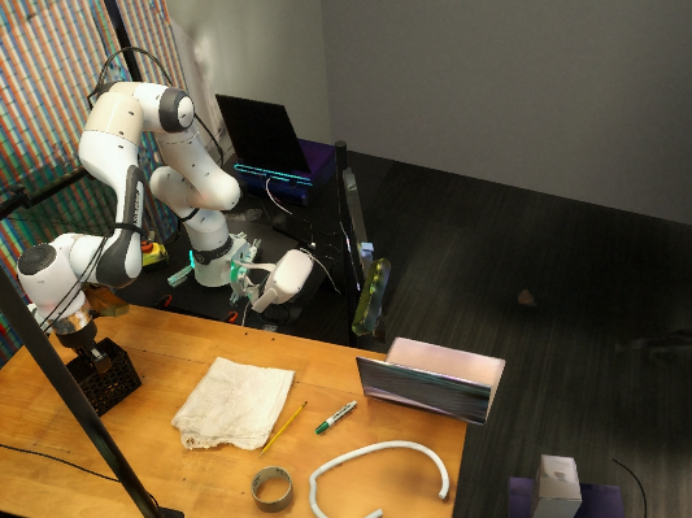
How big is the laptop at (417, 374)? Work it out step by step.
Actual size ≈ 31.5 cm
Edge pixels: (356, 360), (494, 393)
Size in pixels = √((494 - 356)² + (393 - 360)²) = 142 px
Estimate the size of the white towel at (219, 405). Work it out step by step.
Actual size ≈ 23.0 cm
Edge pixels: (187, 399), (278, 416)
Size in pixels = √((278 - 187)² + (416 - 399)²) = 93 px
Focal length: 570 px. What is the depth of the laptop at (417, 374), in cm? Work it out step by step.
Depth = focal length × actual size / size in pixels = 570 × 31.5 / 142 = 126.4 cm
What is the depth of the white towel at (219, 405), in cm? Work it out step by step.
Depth = focal length × actual size / size in pixels = 570 × 23.0 / 93 = 141.0 cm
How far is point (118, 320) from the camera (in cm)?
159.8
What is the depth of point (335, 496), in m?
1.245
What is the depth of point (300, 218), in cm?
213.9
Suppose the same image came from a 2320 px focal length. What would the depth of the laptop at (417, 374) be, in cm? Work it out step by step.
Depth = focal length × actual size / size in pixels = 2320 × 31.5 / 142 = 514.6 cm
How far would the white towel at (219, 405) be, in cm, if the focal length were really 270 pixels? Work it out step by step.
Depth = focal length × actual size / size in pixels = 270 × 23.0 / 93 = 66.8 cm
